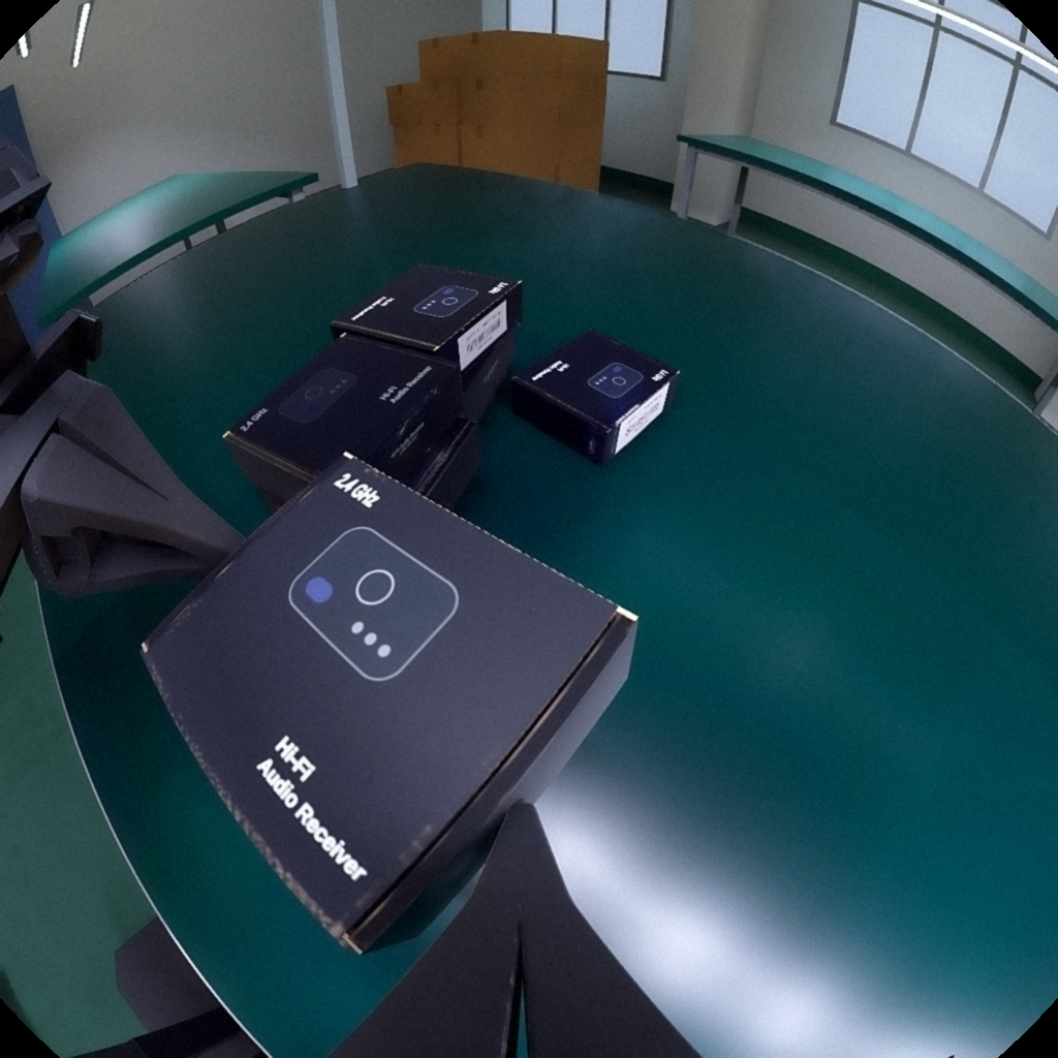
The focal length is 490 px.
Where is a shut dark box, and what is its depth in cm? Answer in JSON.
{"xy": [623, 383], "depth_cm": 36.3}
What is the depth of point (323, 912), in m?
0.067
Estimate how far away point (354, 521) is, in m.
0.130
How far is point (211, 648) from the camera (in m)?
0.107
